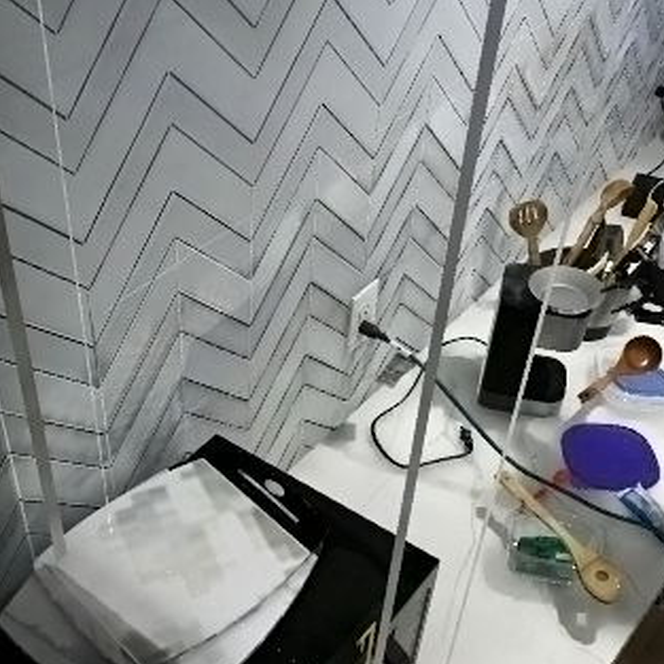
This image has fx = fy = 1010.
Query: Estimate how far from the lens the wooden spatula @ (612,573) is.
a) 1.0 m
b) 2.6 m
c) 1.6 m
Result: c)
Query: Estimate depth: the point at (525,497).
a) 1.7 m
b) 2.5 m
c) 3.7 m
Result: a)
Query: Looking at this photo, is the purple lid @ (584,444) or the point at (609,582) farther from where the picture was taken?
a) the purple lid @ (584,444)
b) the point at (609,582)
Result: a)
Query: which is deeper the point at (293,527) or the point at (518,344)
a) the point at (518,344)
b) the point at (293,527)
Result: a)
